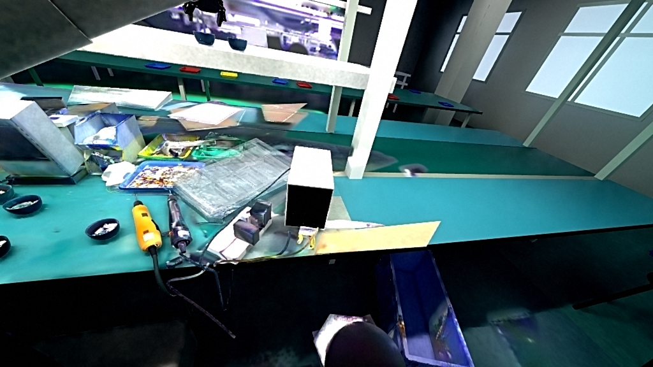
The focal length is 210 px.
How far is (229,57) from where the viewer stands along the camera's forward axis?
0.657 m

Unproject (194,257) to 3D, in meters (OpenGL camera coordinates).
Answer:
(-0.347, -0.195, -0.539)

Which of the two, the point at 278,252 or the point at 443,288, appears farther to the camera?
the point at 443,288

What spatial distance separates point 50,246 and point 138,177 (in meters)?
0.291

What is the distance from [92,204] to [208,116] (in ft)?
2.817

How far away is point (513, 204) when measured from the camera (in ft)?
3.395

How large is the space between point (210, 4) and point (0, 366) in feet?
2.942

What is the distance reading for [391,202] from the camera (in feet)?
2.902

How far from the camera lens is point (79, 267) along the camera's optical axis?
0.475m

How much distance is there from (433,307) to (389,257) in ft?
1.092

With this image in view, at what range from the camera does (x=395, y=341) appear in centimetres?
93.7

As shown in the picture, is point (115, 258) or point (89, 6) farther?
point (115, 258)

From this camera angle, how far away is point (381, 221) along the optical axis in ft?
2.535

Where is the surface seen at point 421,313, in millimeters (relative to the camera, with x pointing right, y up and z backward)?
(547, -749, -1185)

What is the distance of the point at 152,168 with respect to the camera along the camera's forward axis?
0.791 metres

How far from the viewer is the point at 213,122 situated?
125.1cm

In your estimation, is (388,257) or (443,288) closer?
(443,288)
